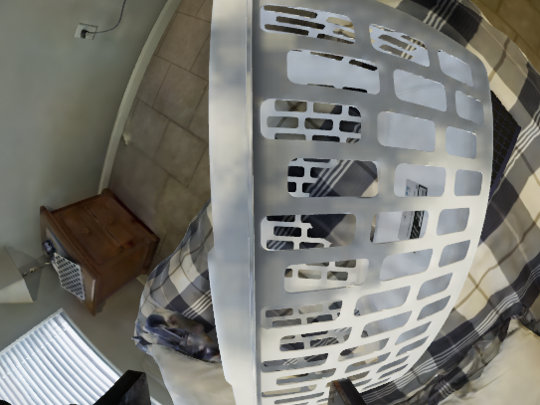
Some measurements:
the white laundry basket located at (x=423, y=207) vertical displacement from gripper boresight, wrist camera: 7.9 cm up
fingertip approach offset of the white laundry basket: 7.3 cm
the white laundry basket L/R of the jaws: right
